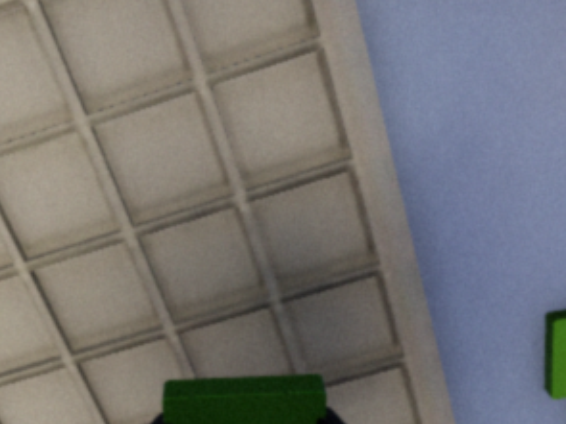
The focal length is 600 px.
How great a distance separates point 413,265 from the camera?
0.512ft

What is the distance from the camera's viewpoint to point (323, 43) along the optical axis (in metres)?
0.135

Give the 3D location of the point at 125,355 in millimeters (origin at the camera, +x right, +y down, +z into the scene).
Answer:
(-43, 39, 160)

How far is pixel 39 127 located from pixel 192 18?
44 millimetres

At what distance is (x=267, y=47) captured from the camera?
0.137 m

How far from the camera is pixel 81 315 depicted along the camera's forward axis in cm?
15.5

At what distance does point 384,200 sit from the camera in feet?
0.490

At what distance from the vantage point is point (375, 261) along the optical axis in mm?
157

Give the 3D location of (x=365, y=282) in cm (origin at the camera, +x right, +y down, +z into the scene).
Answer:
(2.1, 1.8, 16.0)

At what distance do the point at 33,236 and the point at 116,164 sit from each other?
29 mm

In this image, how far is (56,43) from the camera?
0.130 metres

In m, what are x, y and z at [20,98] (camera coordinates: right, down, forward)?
(-0.061, -0.026, 0.134)

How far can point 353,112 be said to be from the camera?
141 millimetres

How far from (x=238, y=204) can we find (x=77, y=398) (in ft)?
0.242

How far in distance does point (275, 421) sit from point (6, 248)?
0.281ft

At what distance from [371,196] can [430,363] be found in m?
0.052

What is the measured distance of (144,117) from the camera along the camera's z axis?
13.9cm
